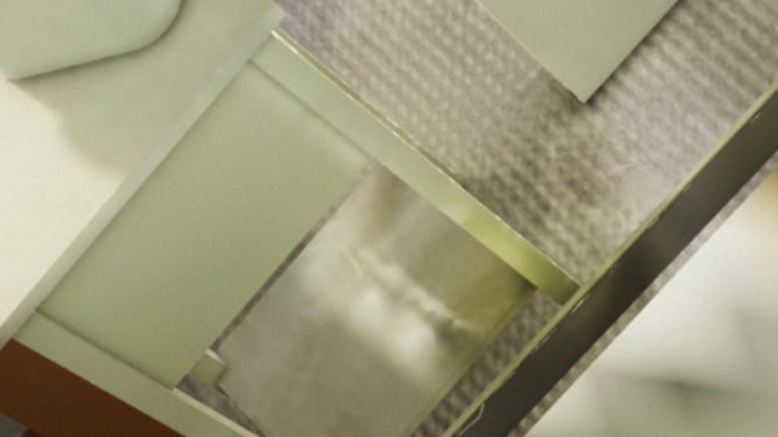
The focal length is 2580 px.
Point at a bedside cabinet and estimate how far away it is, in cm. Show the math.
Pixel: (189, 133)
Edges: (67, 368), (337, 75)
Span in pixels = √((337 − 67)² + (368 − 75)²) = 398 px
Physical span ≈ 36.4 cm
Depth = focal length × physical span / span in pixels = 2580 × 36.4 / 398 = 236.0 cm
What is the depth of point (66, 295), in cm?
231.9
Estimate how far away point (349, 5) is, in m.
3.127
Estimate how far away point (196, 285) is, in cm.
241.1
